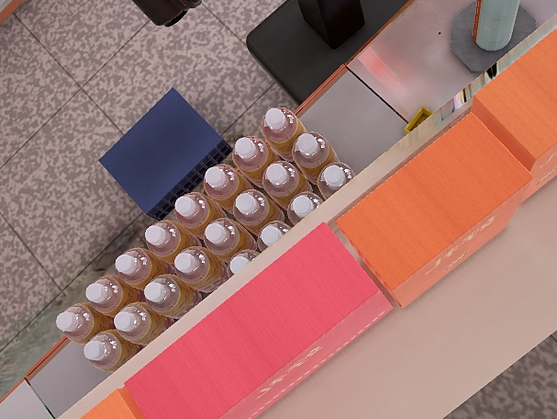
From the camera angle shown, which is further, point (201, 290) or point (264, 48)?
point (264, 48)

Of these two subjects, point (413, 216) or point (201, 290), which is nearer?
point (413, 216)

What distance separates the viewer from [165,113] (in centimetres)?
266.3

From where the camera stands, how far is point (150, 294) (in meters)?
1.29

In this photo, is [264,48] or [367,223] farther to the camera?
[264,48]

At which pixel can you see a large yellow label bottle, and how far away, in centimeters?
[258,212], 130.9 centimeters

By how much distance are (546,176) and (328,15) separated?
1323 mm

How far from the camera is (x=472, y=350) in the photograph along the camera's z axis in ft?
3.72

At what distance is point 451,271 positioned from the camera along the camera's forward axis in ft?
3.82

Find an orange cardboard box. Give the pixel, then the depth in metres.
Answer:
(425, 219), 0.860 metres

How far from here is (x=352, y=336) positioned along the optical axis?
1.11m

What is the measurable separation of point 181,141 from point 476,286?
1.67 meters

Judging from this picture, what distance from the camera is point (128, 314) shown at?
1290 mm

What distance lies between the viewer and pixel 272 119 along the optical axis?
1306 mm

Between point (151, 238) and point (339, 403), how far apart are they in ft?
1.49

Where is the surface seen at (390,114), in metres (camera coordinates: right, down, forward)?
(0.227, -0.193, 1.441)

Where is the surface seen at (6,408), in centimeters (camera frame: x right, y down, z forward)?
(-57.8, 42.3, 148.6)

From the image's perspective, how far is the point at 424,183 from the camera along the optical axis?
0.87m

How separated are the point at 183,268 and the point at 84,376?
37.9 centimetres
